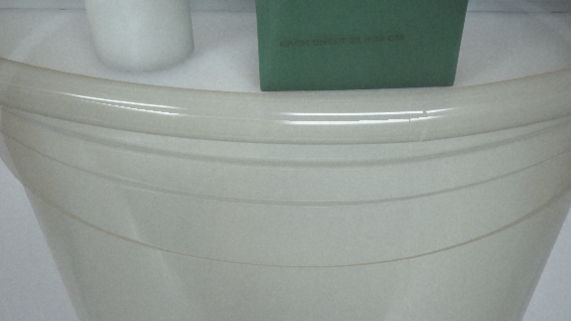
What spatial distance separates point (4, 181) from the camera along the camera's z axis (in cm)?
29.6

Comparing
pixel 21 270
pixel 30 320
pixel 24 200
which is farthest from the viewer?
pixel 24 200

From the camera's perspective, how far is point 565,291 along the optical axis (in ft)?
0.776

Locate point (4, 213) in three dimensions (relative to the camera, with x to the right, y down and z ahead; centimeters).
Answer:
(-12.5, 2.3, 27.7)

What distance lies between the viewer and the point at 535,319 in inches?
8.89

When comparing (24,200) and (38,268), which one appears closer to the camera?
(38,268)

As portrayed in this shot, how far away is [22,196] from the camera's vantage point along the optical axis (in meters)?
0.286

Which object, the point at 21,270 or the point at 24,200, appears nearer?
the point at 21,270

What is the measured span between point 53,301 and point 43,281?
1.2 cm

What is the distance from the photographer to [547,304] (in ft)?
0.759

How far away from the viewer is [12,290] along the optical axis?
239mm

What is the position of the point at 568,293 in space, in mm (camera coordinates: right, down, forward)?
(108, 51, 236)

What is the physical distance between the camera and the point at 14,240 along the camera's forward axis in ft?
0.859

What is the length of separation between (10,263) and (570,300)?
0.219 meters

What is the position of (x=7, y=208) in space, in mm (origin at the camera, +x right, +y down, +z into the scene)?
(-125, 21, 279)

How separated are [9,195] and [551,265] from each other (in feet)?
0.784

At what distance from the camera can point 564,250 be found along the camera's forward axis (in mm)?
255

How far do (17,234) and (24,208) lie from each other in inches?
0.69

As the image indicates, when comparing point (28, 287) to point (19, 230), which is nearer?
point (28, 287)

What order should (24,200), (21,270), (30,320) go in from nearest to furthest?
1. (30,320)
2. (21,270)
3. (24,200)

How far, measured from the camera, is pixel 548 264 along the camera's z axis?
248 mm
